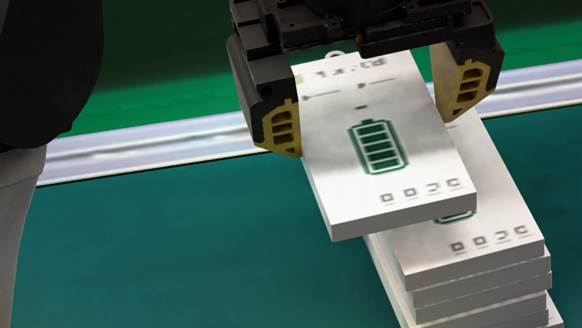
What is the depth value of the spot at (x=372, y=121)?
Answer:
~1.011 metres
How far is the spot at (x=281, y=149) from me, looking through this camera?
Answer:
~0.989 metres
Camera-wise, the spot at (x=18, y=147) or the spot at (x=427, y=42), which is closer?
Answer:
the spot at (x=18, y=147)
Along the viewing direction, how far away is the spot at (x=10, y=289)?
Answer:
~0.761 metres
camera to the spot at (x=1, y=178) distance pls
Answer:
~0.716 metres
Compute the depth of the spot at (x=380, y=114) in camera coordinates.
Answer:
~1.015 metres
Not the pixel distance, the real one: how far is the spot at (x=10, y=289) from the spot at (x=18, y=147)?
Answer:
~0.086 metres
